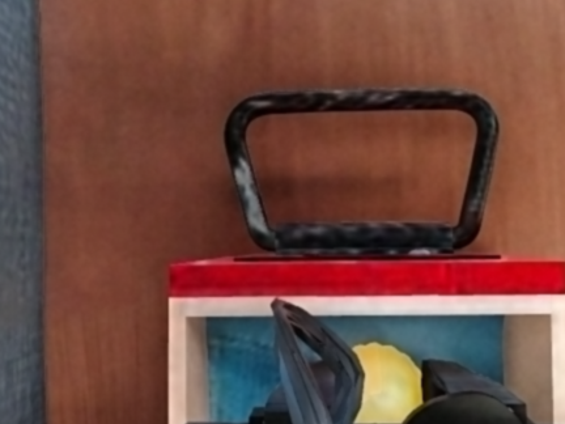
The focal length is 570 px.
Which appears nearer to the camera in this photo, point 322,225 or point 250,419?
point 250,419

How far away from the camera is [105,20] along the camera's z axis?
0.841 ft

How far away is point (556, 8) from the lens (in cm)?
23.5

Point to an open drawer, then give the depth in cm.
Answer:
(349, 272), 15.6 cm

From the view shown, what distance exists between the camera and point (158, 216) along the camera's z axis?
25.0 cm

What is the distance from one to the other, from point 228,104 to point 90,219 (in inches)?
3.02

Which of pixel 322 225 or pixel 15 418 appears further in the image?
pixel 15 418

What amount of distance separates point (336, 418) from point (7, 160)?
206 mm

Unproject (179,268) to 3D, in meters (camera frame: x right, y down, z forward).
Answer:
(-0.028, 0.016, 0.161)

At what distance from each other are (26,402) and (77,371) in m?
0.028

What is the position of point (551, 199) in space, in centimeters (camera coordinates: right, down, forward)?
(11.4, -0.5, 23.1)

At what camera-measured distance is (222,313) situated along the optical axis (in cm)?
16.0

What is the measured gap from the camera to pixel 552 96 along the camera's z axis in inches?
9.19

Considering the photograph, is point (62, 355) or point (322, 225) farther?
point (62, 355)

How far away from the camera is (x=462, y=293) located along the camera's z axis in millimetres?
152

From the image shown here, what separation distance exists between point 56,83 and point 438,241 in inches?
6.96

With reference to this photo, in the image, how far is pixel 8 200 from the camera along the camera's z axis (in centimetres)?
24.7

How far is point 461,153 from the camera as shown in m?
0.237
